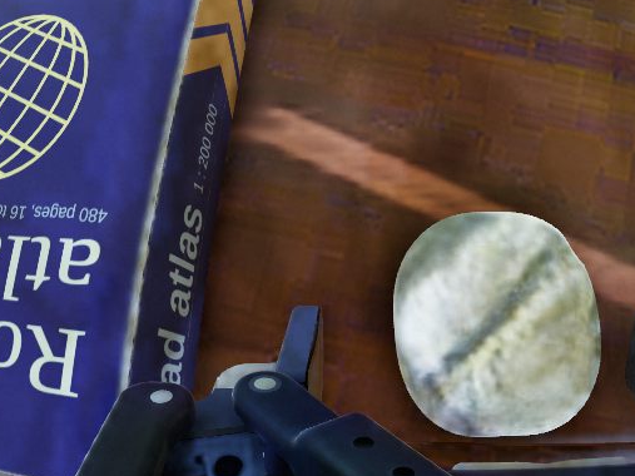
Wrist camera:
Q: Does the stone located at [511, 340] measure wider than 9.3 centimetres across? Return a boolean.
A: False
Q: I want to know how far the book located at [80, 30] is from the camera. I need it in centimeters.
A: 17.2
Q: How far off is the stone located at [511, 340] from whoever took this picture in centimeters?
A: 15.1
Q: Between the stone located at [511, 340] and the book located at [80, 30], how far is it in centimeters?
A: 15.1
